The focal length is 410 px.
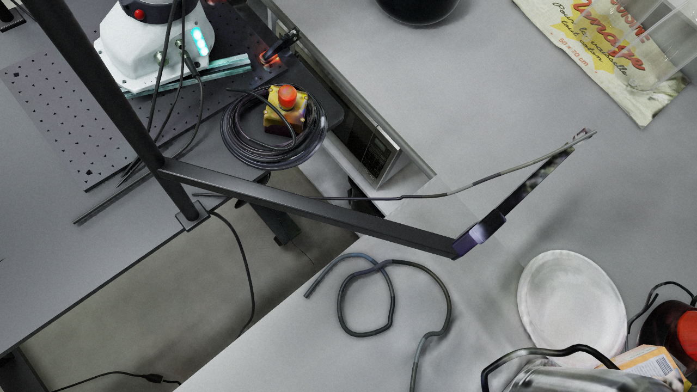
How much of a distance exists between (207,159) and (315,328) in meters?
0.380

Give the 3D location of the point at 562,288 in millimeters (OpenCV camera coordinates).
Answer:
(440, 191, 845)

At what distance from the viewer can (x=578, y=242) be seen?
891mm

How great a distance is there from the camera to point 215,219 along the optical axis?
67.51 inches

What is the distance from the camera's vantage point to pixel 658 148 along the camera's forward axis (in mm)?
1016

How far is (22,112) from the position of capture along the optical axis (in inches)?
30.29

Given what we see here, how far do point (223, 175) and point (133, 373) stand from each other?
1303mm

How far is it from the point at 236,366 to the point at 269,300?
0.939 m

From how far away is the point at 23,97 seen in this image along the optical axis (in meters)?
0.767

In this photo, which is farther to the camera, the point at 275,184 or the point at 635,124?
the point at 275,184

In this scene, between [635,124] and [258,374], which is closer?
[258,374]

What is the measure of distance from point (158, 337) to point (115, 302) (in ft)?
0.698

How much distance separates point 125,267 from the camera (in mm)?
705

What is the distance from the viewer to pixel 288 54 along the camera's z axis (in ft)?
2.965

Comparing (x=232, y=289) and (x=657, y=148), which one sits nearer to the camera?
(x=657, y=148)

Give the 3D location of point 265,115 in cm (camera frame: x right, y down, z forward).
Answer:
(-15.8, -15.2, 77.9)

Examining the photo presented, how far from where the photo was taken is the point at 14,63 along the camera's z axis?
787 millimetres

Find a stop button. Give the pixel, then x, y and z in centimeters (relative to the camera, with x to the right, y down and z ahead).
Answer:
(295, 99), at (-9.8, -17.9, 76.0)
